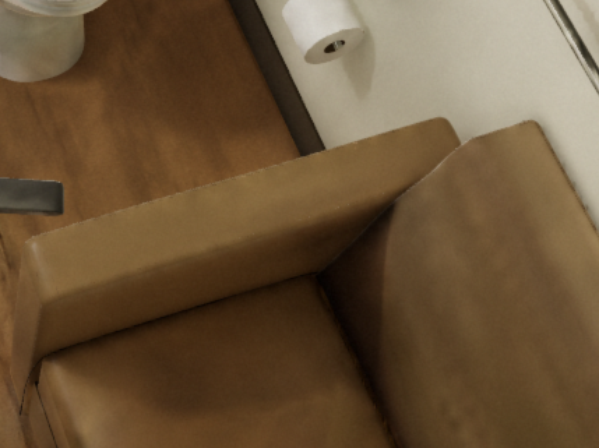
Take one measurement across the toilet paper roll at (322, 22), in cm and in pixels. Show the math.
Physical span ~ 11.7 cm
Edge pixels: (293, 37), (351, 8)
Apparent span = sqrt((351 - 293)**2 + (37 - 8)**2) = 65 px
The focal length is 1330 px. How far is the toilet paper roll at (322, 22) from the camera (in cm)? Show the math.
Distance = focal length * physical span / apparent span = 1330 * 11.7 / 65 = 239.4 cm
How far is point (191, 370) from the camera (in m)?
2.091
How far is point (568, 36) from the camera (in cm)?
171.6
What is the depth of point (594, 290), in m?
1.830
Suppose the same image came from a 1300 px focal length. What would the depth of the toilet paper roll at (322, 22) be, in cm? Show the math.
Distance = focal length * physical span / apparent span = 1300 * 11.7 / 65 = 234.0 cm
